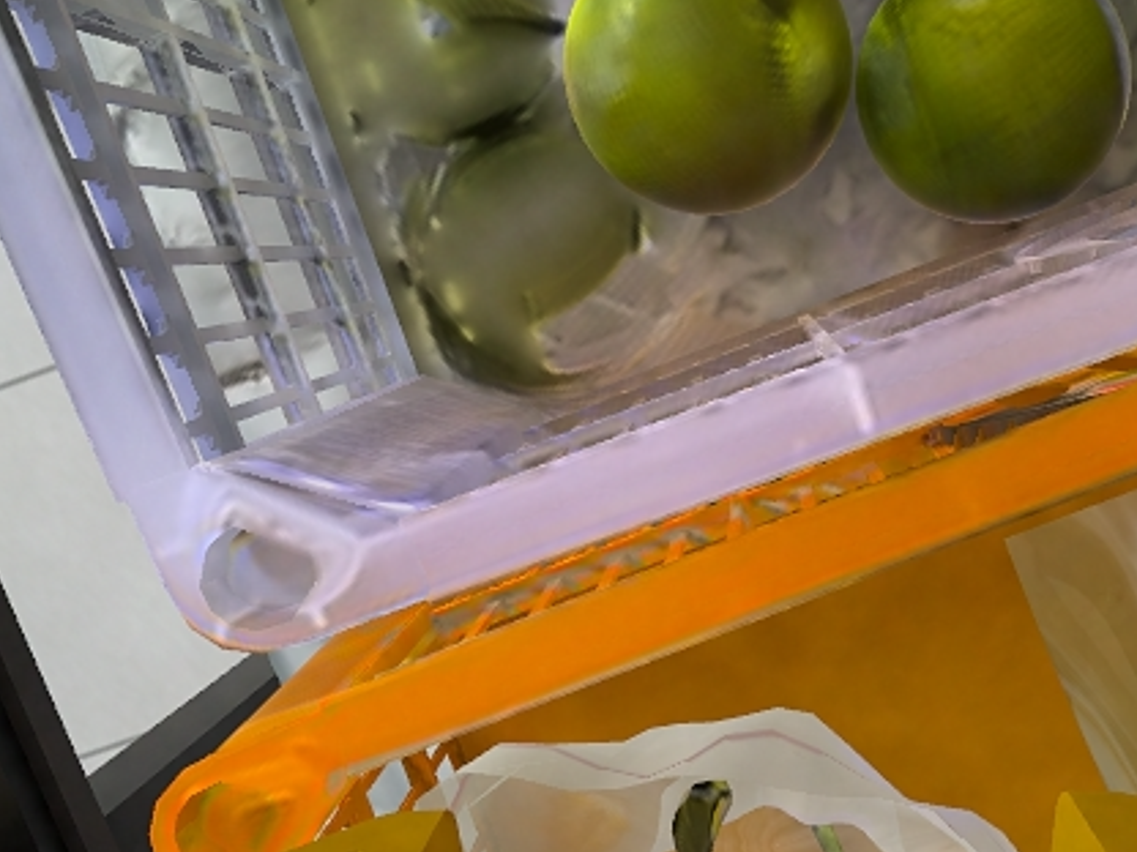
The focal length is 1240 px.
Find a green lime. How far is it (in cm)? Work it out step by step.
Position in the image: (763, 53)
Endpoints: (563, 62), (852, 62)
Size in the image = 852 - 563 = 289 px
Actual size ~ 5.8 cm
Depth = focal length * actual size / size in the image = 1240 * 5.8 / 289 = 24.9 cm
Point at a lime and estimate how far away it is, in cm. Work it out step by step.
Position in the image: (1007, 113)
Endpoints: (855, 81), (1131, 81)
Size in the image = 1131 - 855 = 276 px
Actual size ~ 5.6 cm
Depth = focal length * actual size / size in the image = 1240 * 5.6 / 276 = 25.2 cm
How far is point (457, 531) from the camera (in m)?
0.182
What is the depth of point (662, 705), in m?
0.323
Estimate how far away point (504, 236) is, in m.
0.299
